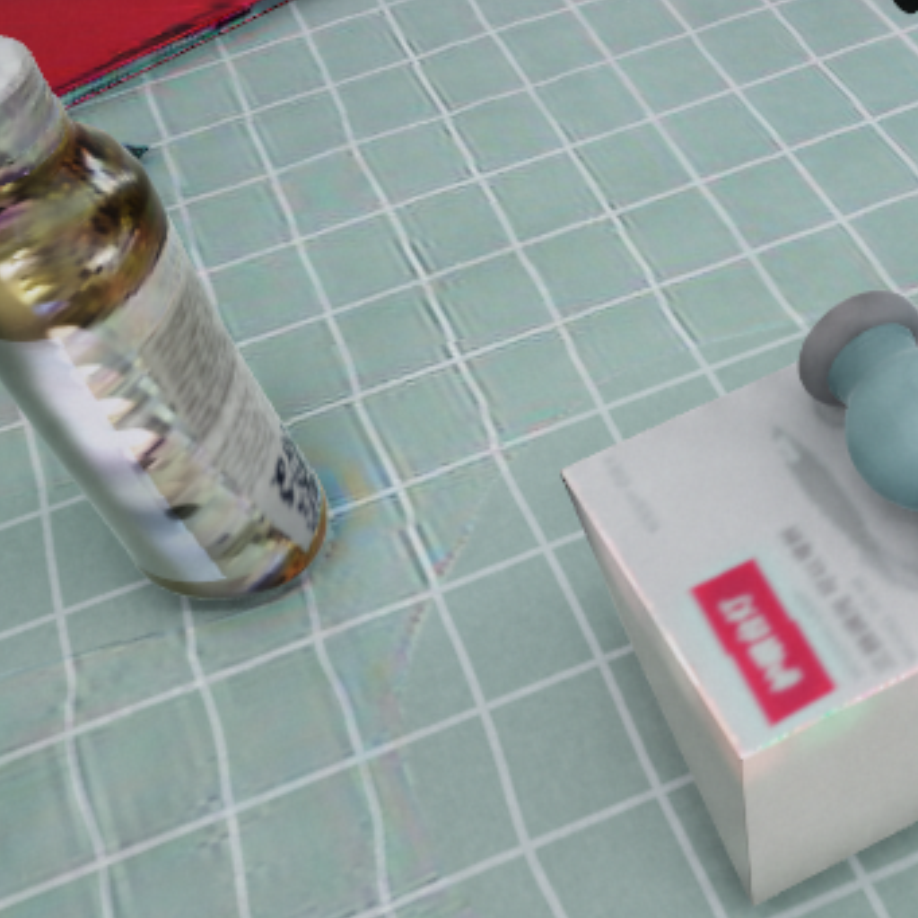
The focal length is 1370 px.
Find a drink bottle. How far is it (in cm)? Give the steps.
Location: (144, 391)
Endpoints: (35, 429), (215, 309)
Size in the image = √((215 - 35)² + (429 - 309)²) = 216 px
True size ≈ 5.8 cm
Depth = focal length × true size / size in the image = 1370 × 5.8 / 216 = 36.8 cm
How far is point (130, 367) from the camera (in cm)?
35.9
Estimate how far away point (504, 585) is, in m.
0.432
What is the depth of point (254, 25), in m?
0.645
